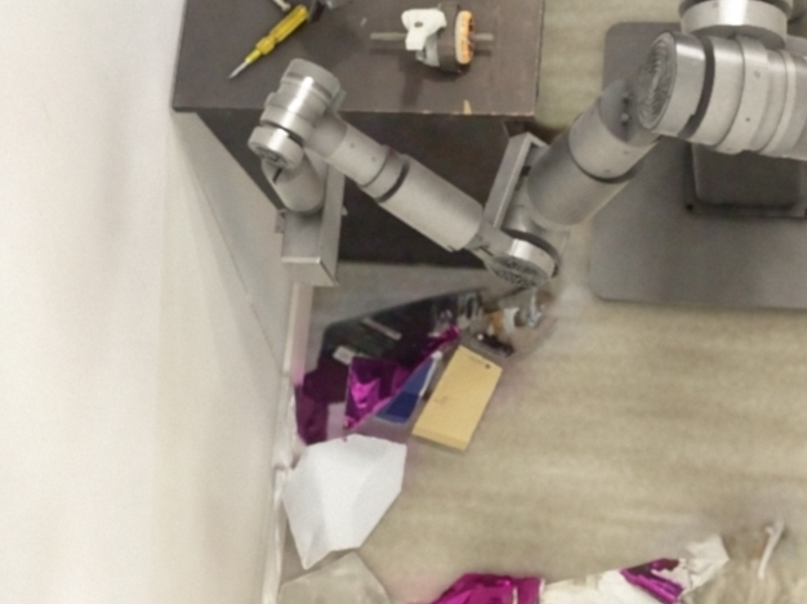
Does the white paper sheet at (352, 484) fit in 10cm of space side to side?
[a] Yes
[b] No
[b] No
